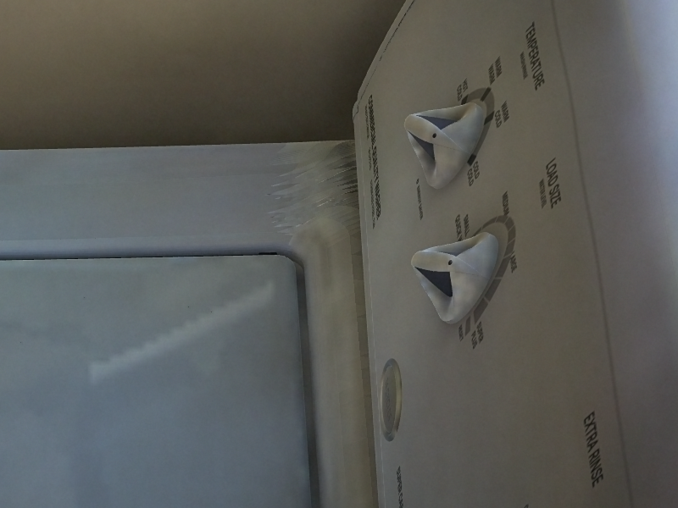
In this image, the depth of the washing machine knob at pixel column 459, row 284 is roughly 1.39 m.
The picture puts the spot at pixel column 25, row 308 at a depth of 1.56 m.
Measured from the camera, the spot at pixel column 494, row 304 is 1.37 m away.
The spot at pixel column 173, row 130 is at a depth of 1.74 m.
The distance between the lens and the spot at pixel column 91, row 388 is 1.51 m.
The segment joining the spot at pixel column 25, row 308 and the washing machine knob at pixel column 459, row 284 has a length of 0.25 m.
The distance from the camera to the spot at pixel column 332, row 200 is 1.62 m.
Looking through the camera, the spot at pixel column 65, row 356 is about 1.53 m away.
